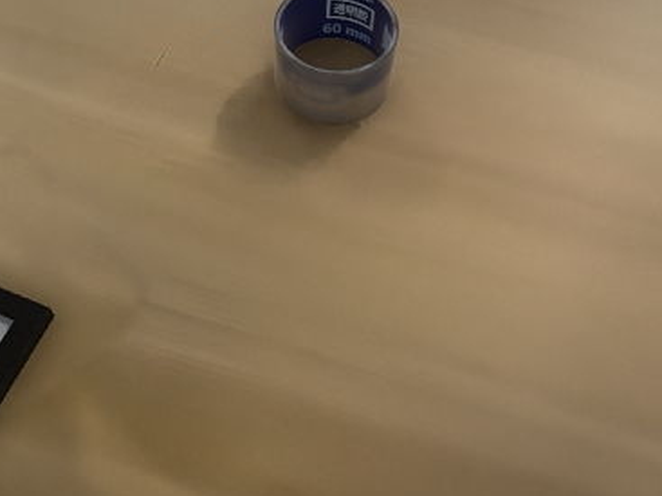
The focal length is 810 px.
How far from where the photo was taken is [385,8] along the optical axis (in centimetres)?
55.2

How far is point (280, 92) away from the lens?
1.872 feet

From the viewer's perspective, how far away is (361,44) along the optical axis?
0.600m

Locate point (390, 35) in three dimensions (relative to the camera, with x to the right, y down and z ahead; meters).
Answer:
(0.041, -0.146, 0.556)

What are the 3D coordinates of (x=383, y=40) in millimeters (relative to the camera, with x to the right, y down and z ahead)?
(37, -147, 575)

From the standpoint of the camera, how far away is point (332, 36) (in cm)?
60.3

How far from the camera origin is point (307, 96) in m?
0.545

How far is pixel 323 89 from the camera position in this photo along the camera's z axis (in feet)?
1.749

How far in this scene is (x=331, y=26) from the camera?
1.945 feet

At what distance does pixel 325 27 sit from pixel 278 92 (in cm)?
6.3

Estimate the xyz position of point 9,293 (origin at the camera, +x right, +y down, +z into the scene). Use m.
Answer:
(-0.193, 0.027, 0.480)

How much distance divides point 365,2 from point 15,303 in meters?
0.307

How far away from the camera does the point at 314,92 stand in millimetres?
539

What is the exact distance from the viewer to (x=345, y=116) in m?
0.559
